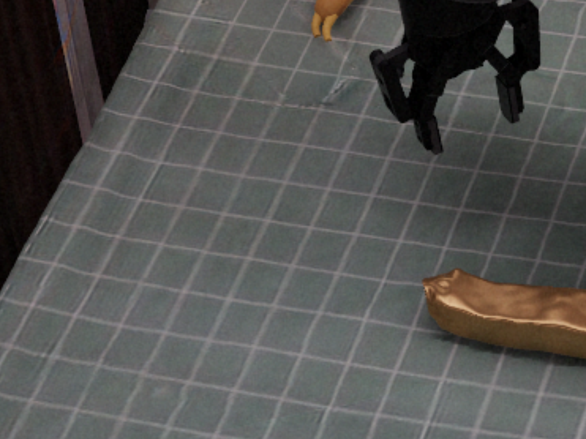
(1) How much distance separates the camera from the point at <457, 311>? I need it in feet. Leave out the unit.
Solution: 6.4
(2) How far are the point at <548, 294> and the point at <428, 54> from each other? I need it in feet. Leave out the unit.
Solution: 0.7
(3) Can you tell how far the point at <533, 286> is from the camera? I need it in feet. Leave out the unit.
Solution: 6.5
(4) So how far away from us is the golden snack package at <550, 310> in this picture? I need it in feet. Leave out the unit.
Solution: 6.4
(5) What's the camera's distance to the point at <428, 54>? I need it in feet. Leave out the unit.
Solution: 6.5
